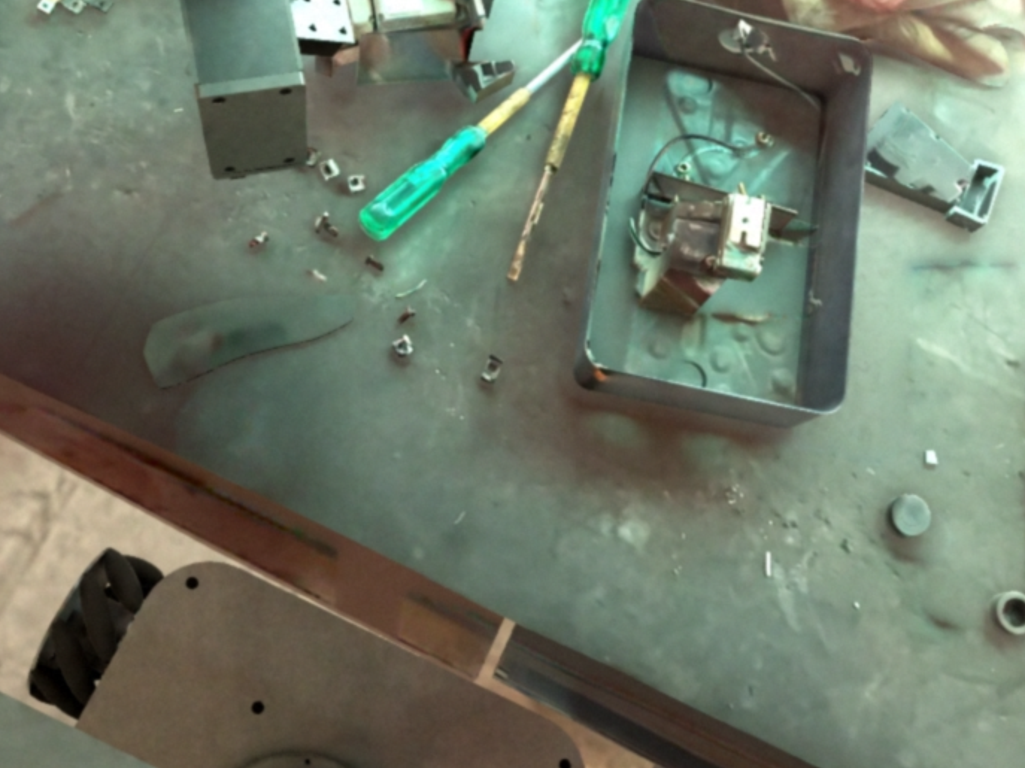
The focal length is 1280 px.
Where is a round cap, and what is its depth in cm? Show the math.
Location: (906, 524)
Endpoints: (884, 523), (927, 509)
Apparent span = sqrt((927 - 884)^2 + (523 - 509)^2) = 45 px
Actual span: about 2.4 cm
Distance from the camera = focal length * actual span / apparent span = 1280 * 2.4 / 45 = 68.3 cm
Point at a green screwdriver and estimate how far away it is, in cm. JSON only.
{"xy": [609, 5], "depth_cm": 75.2}
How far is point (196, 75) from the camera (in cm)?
51.0
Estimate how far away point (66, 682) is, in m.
1.381
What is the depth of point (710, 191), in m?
0.717
